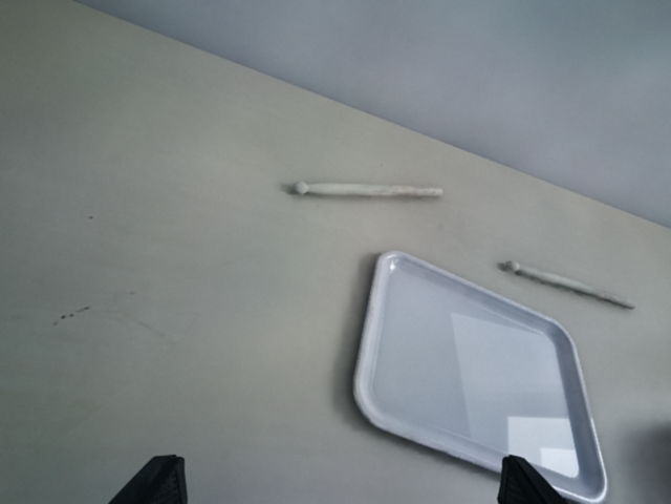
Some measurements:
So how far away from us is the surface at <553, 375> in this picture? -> roughly 15.8 inches
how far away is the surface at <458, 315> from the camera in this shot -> roughly 15.9 inches
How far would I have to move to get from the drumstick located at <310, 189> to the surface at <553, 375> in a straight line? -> roughly 13.6 inches
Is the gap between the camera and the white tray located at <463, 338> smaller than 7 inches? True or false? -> false
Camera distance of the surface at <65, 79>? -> roughly 15.8 inches
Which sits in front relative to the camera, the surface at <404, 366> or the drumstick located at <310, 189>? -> the surface at <404, 366>
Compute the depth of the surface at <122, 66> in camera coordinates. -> roughly 17.7 inches
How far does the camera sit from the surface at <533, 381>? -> roughly 15.2 inches
